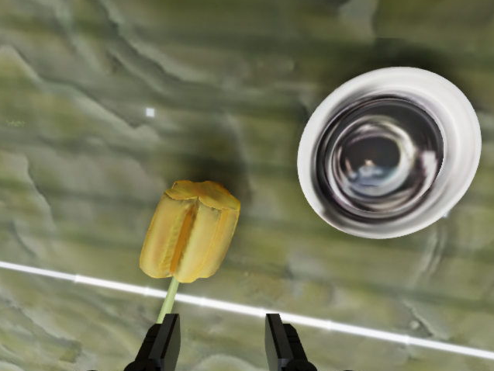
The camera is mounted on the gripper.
**Question:** Give the sideways, vertical and forward/back distances from the fingertips to the point at (x=84, y=230).
[1] left by 4.7 inches, up by 1.0 inches, forward by 4.2 inches
[2] right by 4.7 inches, down by 1.0 inches, forward by 4.2 inches
[3] right by 4.7 inches, up by 1.0 inches, forward by 4.2 inches
[4] left by 4.7 inches, down by 1.0 inches, forward by 4.2 inches
**Answer:** 1

**Question:** How far do you have to raise or lower the gripper, in its own frame, to point straight at the point at (x=215, y=33)?
[1] down by 6.5 inches
[2] up by 6.5 inches
**Answer:** 2

**Question:** Sideways move to line up with the point at (x=215, y=33), please.
**Answer:** Left by 0.2 inches.

**Question:** How far in the gripper's pointing direction does the point at (x=215, y=33) lie beyond the fingertips?
[1] 1.8 inches
[2] 2.9 inches
**Answer:** 2

